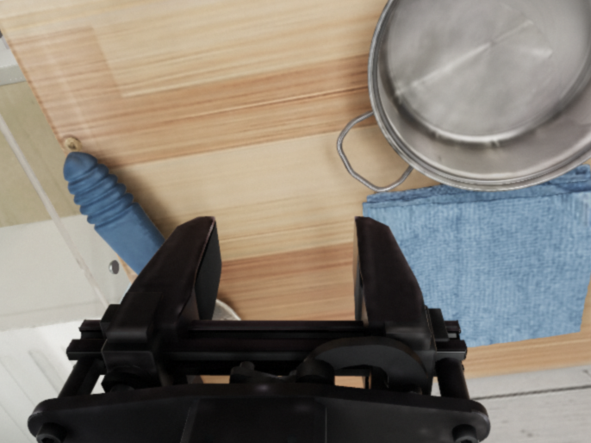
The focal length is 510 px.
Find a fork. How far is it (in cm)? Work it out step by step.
Position in the image: (127, 227)
Opposite edges: (91, 224), (129, 193)
Size in pixels = sqrt((129 - 91)**2 + (224 - 193)**2) = 49 px
Actual size ~ 2.1 cm
Distance from the camera = focal length * actual size / size in pixels = 510 * 2.1 / 49 = 21.9 cm
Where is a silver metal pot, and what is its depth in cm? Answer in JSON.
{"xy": [484, 75], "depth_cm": 20.6}
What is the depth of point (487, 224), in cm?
23.8
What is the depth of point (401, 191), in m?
0.234
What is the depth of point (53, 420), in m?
0.111
